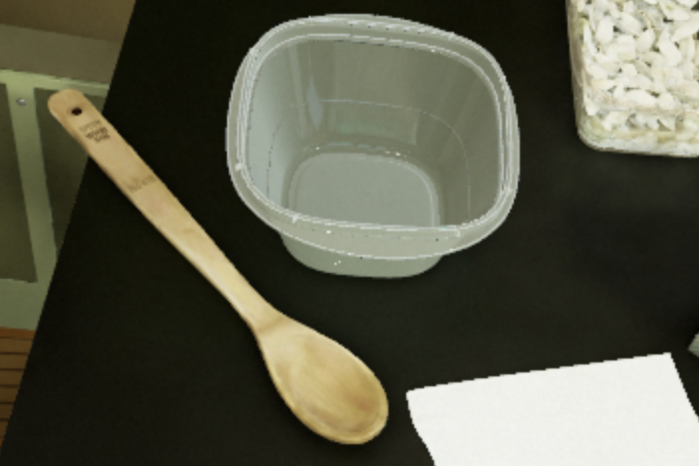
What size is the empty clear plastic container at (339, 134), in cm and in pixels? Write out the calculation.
Physical size ≈ 16.0 cm
Edges: (227, 145), (519, 145)
Apparent size = 519 − 227 = 292 px
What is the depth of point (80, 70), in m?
1.082
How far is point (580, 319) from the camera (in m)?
0.622
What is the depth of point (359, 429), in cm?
53.8
